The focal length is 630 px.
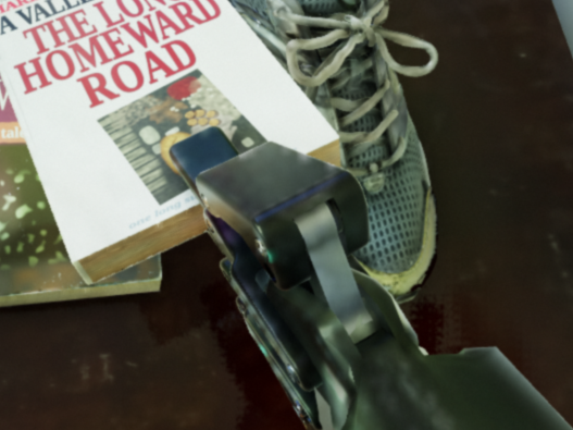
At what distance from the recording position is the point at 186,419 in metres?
0.356

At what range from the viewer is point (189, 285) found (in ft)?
1.235

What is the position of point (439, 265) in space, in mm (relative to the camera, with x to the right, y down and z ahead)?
(97, 32, 397)

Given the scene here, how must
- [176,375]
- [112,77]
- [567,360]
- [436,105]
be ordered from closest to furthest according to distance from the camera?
[112,77]
[176,375]
[567,360]
[436,105]

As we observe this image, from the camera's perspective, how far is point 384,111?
1.117 ft

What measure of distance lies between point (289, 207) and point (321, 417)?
0.236ft

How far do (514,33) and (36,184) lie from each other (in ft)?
1.118

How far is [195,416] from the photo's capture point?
1.170 feet

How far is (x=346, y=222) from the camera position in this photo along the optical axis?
149 mm

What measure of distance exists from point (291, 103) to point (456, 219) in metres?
0.197

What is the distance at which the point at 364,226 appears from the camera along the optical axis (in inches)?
6.06

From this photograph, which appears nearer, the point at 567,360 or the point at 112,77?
the point at 112,77

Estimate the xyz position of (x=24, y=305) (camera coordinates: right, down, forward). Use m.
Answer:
(-0.150, 0.052, 0.364)

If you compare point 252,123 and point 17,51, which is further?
point 17,51

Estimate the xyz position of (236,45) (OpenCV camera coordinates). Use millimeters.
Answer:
(-22, -74, 273)

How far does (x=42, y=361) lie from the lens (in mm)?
356

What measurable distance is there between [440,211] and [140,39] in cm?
22.1

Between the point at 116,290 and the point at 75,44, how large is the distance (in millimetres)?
139

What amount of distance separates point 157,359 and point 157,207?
0.540ft

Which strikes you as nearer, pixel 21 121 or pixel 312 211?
pixel 312 211

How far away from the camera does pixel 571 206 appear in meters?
0.418

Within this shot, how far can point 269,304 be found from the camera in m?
0.182

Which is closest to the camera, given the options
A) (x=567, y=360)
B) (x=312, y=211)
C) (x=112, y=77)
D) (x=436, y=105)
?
(x=312, y=211)
